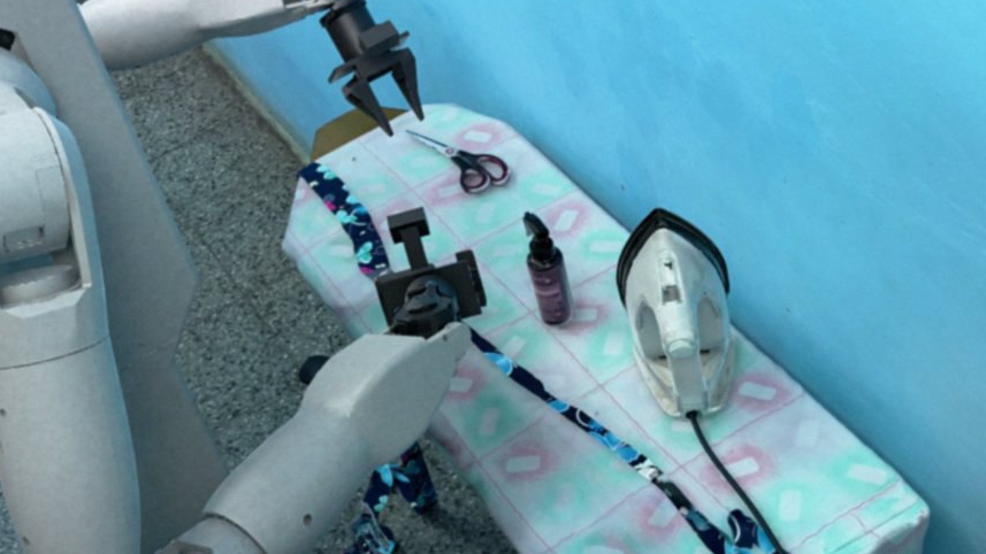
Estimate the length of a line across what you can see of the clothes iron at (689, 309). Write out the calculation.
Real size ≈ 10.8 cm
Edge pixels: (629, 321), (727, 302)
Apparent size = sqrt((727 - 629)^2 + (321 - 302)^2) = 100 px
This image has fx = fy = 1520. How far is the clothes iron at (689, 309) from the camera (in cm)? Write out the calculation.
Depth = focal length * real size / apparent size = 1520 * 10.8 / 100 = 164.2 cm
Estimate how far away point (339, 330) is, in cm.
314.1
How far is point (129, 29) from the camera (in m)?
1.89
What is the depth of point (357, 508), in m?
2.78
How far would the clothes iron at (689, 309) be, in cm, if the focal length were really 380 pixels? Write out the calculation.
Depth = focal length * real size / apparent size = 380 * 10.8 / 100 = 41.0 cm
